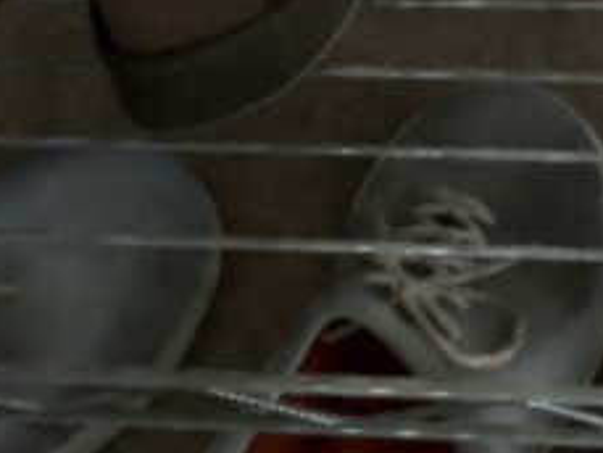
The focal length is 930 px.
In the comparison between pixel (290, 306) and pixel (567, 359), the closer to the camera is pixel (567, 359).
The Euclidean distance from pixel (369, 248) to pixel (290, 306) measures 17 cm.
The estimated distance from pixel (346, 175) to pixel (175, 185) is 9 cm.
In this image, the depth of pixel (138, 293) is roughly 35 cm.
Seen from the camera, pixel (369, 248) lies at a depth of 22 cm.
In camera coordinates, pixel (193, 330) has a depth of 38 cm.
